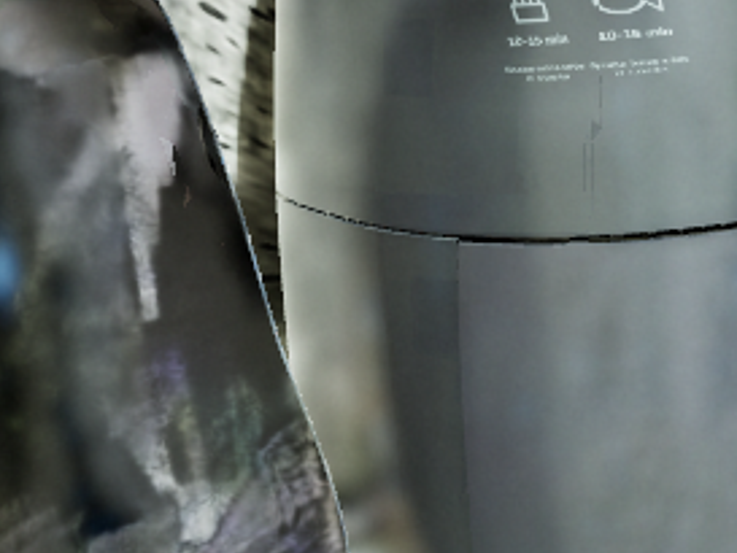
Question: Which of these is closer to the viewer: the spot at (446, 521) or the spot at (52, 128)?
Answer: Between the spot at (446, 521) and the spot at (52, 128), the one closer to the camera is the spot at (52, 128).

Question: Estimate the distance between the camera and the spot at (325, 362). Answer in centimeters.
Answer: The z-distance from the camera to the spot at (325, 362) is 43.1cm.

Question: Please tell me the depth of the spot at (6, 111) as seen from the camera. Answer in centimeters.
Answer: The spot at (6, 111) has a depth from the camera of 27.2cm.

